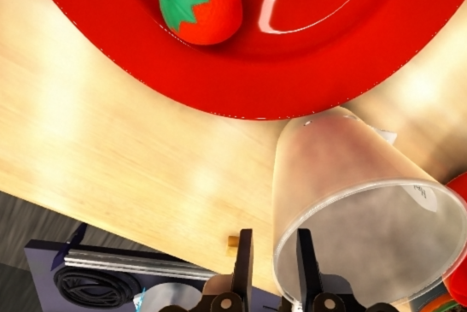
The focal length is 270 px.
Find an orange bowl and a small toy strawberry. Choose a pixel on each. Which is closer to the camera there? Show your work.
Orange bowl: pixel (446, 299), depth ≈ 28.7 cm
Small toy strawberry: pixel (202, 12), depth ≈ 13.2 cm
Comparison: 13.2 < 28.7
Answer: small toy strawberry
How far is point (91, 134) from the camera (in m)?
0.210
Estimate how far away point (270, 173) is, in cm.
24.5
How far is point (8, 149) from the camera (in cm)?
21.1
